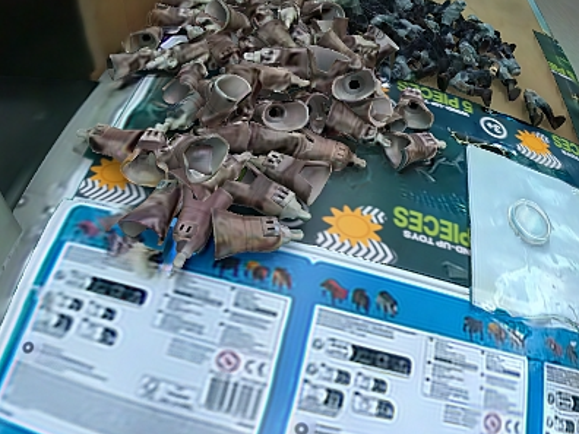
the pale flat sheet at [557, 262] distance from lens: 280 millimeters
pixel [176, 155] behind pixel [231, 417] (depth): 62 millimeters
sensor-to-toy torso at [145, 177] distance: 270 millimeters
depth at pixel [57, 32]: 327 millimeters
